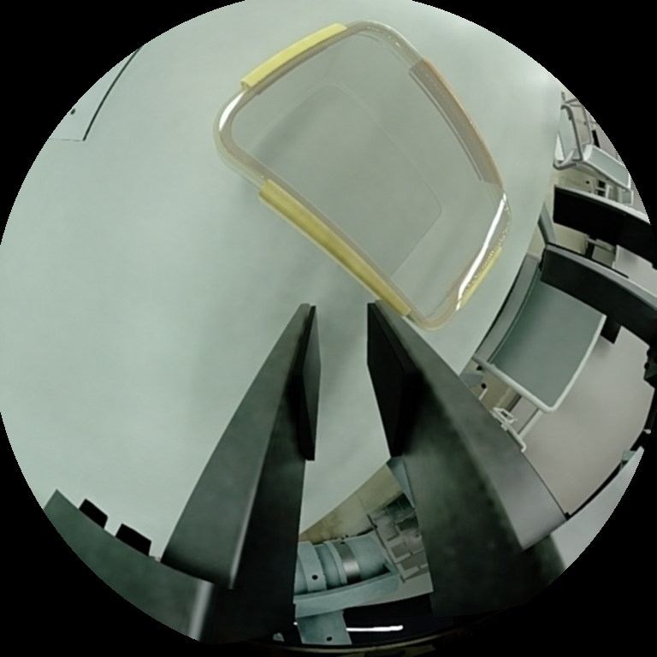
[request] Pixel [511, 258] closer than the clear storage box seen at [334, 152]?
[A] Yes [B] No
[reply] B
[request] Pixel [148, 452] closer than pixel [278, 256]?
[A] Yes [B] No
[reply] B
[request] Pixel [266, 281] closer than pixel [358, 405]?
[A] Yes [B] No
[reply] A
[request] What's the camera depth reading for pixel [328, 279]?
[A] 30.2 cm [B] 19.9 cm
[reply] B
[request] Could you estimate how far pixel [82, 423] is from the camera?
[A] 16.4 cm [B] 66.6 cm [C] 41.7 cm [D] 26.1 cm
[reply] A
[request] How distant is pixel [278, 256] from the clear storage box seen at [334, 152]?
[A] 3.1 cm [B] 18.5 cm [C] 5.6 cm [D] 10.2 cm
[reply] D
[request] what is distance between pixel [266, 281] and pixel [328, 279]
[A] 5.3 cm [B] 8.0 cm
[reply] A
